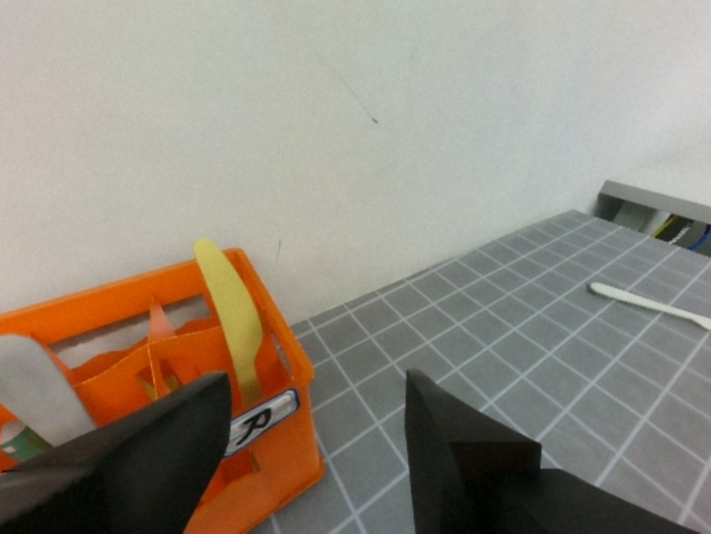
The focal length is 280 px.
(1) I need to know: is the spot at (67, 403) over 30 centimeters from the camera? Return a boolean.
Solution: false
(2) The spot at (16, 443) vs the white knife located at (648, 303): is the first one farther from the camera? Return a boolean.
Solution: false
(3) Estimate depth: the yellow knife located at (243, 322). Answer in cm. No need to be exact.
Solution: The depth is 17 centimeters.
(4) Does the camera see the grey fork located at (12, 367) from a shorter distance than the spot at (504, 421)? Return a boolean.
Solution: true
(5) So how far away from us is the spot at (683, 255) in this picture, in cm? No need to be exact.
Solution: Somewhere near 44 centimeters.
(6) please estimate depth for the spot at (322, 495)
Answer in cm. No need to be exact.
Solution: About 20 centimeters from the camera.
